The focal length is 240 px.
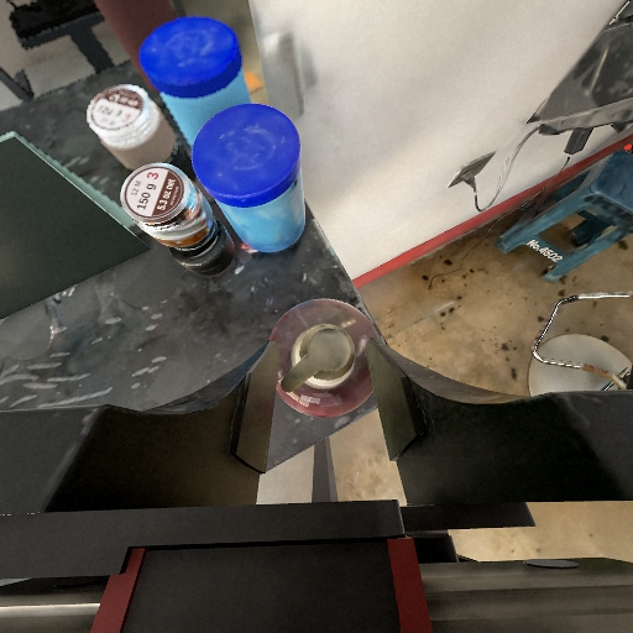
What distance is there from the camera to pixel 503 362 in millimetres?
1306

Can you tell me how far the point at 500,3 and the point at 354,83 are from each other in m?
0.228

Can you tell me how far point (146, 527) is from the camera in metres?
0.025

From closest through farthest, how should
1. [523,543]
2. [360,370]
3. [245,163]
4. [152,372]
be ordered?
[360,370] < [245,163] < [152,372] < [523,543]

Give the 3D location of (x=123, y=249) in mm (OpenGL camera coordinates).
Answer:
(-278, 97, -341)

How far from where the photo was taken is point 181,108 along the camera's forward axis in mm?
253

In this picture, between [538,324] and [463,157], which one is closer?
[463,157]

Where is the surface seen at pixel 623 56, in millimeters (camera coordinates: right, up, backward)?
(607, 514, -470)

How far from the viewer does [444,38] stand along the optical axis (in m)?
0.335

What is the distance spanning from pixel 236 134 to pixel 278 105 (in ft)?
0.372

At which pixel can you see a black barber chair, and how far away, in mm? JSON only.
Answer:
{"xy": [616, 377], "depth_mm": 820}

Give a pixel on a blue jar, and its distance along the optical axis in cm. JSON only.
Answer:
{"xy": [289, 215], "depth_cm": 28.8}

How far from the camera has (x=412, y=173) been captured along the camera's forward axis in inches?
23.82

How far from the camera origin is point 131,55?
204 mm

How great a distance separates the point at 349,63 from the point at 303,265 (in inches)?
10.19

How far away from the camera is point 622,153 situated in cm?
104.6

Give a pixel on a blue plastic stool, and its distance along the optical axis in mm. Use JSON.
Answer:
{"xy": [615, 198], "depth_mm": 999}

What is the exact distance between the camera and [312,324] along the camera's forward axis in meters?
0.175

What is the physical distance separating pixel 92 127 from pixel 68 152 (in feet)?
0.122

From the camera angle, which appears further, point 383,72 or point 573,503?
point 573,503
